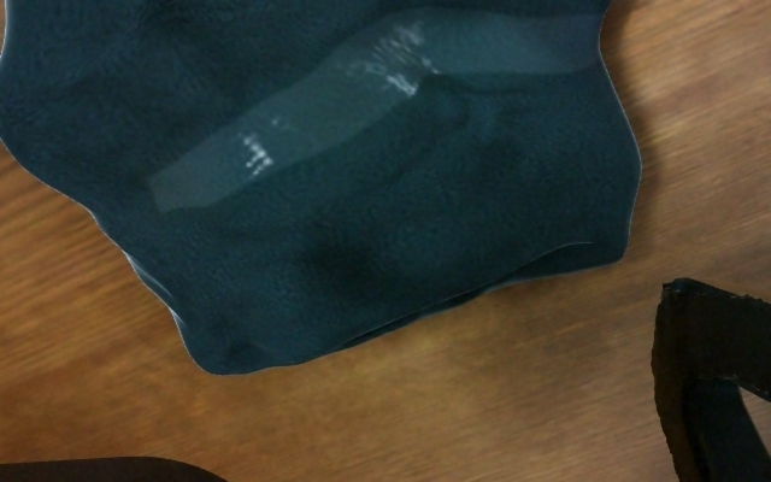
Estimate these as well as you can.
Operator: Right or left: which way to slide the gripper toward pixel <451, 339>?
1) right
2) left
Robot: 1) right
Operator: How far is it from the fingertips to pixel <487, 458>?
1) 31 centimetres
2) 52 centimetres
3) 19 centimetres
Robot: 3) 19 centimetres
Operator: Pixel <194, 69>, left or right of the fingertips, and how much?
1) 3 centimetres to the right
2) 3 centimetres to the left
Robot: 2) 3 centimetres to the left
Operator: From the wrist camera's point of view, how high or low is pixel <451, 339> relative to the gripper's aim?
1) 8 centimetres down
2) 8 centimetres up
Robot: 1) 8 centimetres down
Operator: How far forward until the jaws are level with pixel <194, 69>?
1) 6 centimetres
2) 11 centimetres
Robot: 1) 6 centimetres
